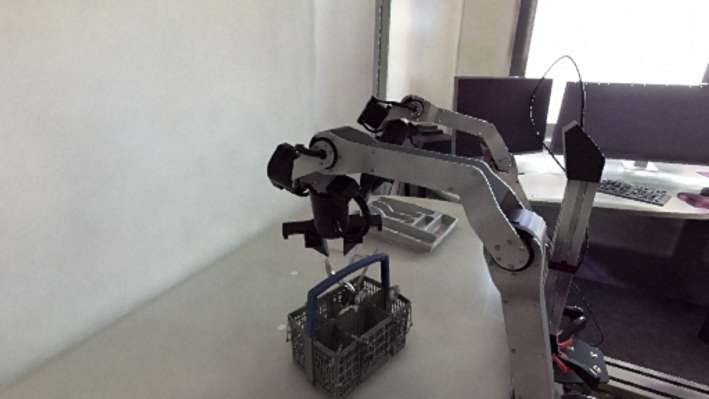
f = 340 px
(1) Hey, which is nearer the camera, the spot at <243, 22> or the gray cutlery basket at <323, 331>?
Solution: gray cutlery basket at <323, 331>
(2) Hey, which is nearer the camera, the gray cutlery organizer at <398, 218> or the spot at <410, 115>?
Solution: spot at <410, 115>
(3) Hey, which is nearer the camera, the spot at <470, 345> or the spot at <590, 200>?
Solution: spot at <590, 200>
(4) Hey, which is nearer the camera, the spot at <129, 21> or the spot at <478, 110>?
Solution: spot at <129, 21>
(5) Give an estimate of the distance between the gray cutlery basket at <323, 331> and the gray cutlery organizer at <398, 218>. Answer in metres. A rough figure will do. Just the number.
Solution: 0.82
